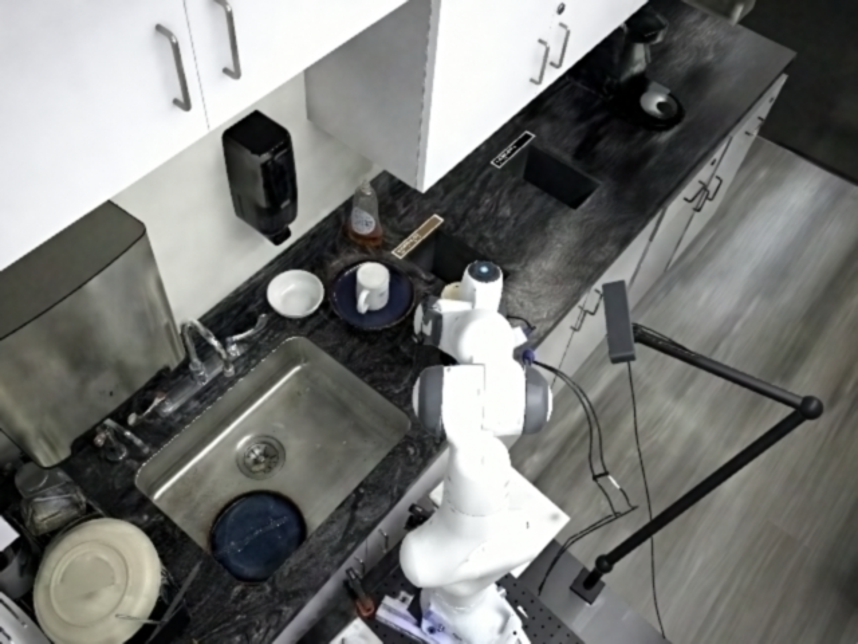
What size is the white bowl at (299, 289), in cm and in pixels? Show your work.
Actual span ≈ 13.9 cm
Edge pixels: (267, 293), (323, 293)
Span in pixels = 323 - 267 = 56 px
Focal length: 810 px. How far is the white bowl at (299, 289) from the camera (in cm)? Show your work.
Depth = focal length × actual span / span in pixels = 810 × 13.9 / 56 = 201.1 cm
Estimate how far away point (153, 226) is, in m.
1.584
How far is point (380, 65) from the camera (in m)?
1.520
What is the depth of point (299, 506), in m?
1.911
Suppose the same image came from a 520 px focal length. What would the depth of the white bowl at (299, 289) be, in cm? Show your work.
Depth = focal length × actual span / span in pixels = 520 × 13.9 / 56 = 129.1 cm
